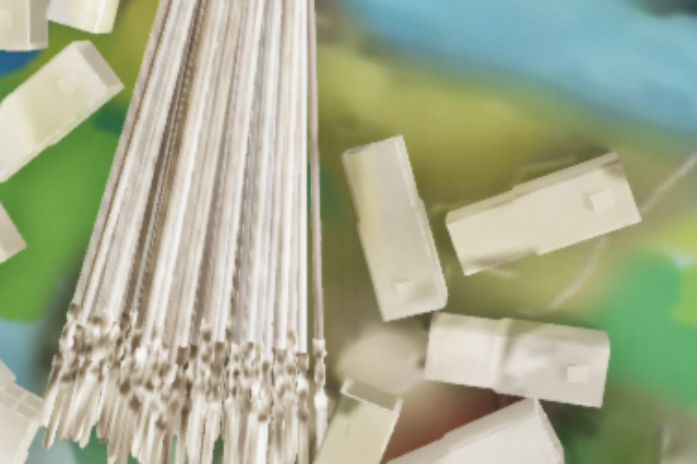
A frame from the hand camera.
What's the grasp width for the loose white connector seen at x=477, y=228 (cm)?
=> 1.1 cm
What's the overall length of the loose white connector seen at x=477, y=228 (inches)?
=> 1.0 in
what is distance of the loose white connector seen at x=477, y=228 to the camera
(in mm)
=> 200 mm
